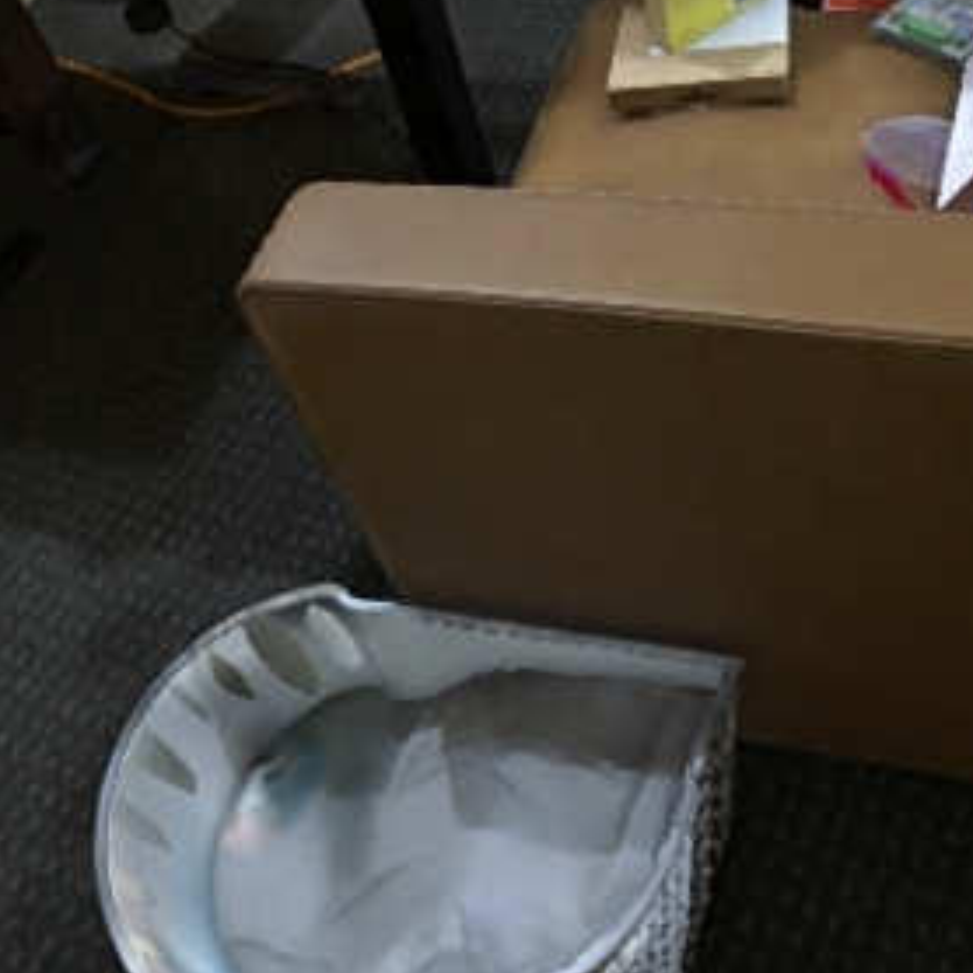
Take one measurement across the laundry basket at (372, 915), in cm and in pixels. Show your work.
Actual span: about 48.3 cm
Edges: (102, 796), (706, 905)
Span in pixels = sqrt((706 - 102)^2 + (905 - 796)^2) = 614 px
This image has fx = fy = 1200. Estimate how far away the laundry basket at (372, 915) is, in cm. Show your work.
Distance from the camera = focal length * actual span / span in pixels = 1200 * 48.3 / 614 = 94.4 cm
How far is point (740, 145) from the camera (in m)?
1.053
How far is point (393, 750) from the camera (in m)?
1.060
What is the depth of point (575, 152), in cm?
111.6
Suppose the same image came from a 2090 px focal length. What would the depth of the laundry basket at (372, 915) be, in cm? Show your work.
Distance from the camera = focal length * actual span / span in pixels = 2090 * 48.3 / 614 = 164.4 cm
